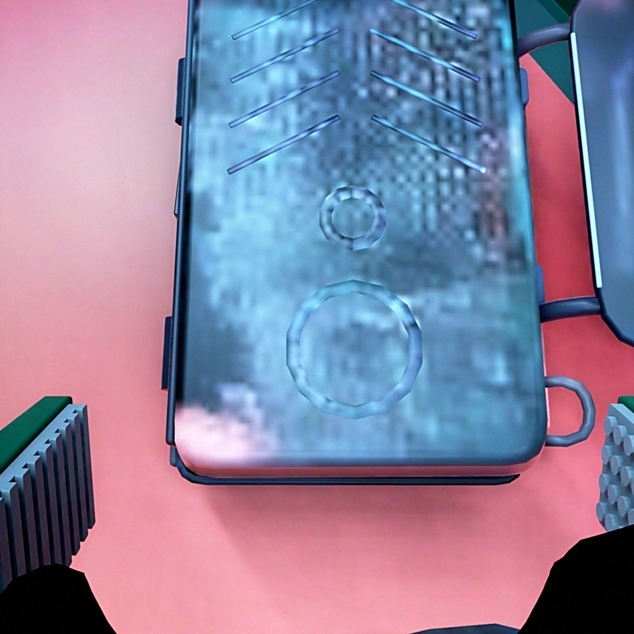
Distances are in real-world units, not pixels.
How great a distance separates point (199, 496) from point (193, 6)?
123 millimetres

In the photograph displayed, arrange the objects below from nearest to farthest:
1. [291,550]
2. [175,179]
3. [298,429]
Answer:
1. [298,429]
2. [291,550]
3. [175,179]

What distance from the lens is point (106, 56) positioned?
0.229 meters

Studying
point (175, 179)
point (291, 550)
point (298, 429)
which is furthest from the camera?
point (175, 179)

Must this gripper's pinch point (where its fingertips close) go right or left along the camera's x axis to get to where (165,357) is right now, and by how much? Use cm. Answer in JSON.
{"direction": "left", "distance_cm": 3.8}

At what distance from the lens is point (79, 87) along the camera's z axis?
0.742 feet

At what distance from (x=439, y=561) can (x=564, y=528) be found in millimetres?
34

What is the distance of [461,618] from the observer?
187 millimetres

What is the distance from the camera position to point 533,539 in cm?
19.2

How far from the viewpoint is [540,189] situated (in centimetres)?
21.7

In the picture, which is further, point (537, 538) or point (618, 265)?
point (537, 538)

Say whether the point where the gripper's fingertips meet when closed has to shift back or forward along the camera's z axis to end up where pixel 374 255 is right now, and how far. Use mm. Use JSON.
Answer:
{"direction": "forward", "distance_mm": 18}

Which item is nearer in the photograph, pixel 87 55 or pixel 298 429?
pixel 298 429

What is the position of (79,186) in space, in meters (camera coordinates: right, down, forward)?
(-0.070, -0.038, 0.218)

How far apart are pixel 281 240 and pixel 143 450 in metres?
0.075

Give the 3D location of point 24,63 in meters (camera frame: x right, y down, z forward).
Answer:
(-0.090, -0.078, 0.228)

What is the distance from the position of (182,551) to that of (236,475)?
48 millimetres

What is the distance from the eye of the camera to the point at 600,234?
0.159m

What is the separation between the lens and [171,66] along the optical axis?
0.228 meters

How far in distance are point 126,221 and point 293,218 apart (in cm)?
7.4

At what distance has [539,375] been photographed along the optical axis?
152mm

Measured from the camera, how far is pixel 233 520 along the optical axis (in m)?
0.193

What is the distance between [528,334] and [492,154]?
0.136ft

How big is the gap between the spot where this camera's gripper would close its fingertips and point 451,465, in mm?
25

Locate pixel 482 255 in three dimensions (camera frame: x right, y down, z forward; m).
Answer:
(0.036, -0.013, 0.159)

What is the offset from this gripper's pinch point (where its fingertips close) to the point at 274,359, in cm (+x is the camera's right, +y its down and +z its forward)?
(-1.4, -1.3, 1.3)

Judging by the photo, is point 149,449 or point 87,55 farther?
point 87,55
